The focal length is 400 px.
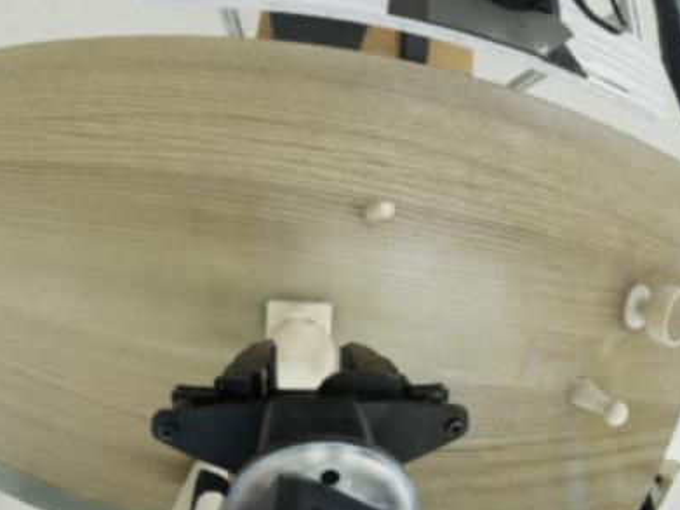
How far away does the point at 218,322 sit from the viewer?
0.26 m

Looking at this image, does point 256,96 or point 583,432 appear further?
point 583,432

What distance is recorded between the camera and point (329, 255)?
0.873 feet

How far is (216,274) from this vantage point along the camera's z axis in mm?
259

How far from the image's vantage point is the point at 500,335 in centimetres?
28.3

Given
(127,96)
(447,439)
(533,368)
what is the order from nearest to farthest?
(447,439)
(127,96)
(533,368)

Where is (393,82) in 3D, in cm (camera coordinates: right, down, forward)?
(4.1, -12.3, 26.4)

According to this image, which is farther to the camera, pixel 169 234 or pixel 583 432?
pixel 583 432

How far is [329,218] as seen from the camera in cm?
26.5

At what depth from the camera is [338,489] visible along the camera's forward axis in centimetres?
6.8

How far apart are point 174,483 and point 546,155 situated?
398 millimetres

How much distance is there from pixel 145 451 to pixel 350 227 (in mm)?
238

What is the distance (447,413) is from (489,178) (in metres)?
0.20

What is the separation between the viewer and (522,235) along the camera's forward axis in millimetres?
280

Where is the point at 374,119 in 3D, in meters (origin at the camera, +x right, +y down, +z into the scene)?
(0.025, -0.094, 0.264)

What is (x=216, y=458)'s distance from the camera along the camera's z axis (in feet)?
0.36

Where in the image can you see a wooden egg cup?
[668,328]

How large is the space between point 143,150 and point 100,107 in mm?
55
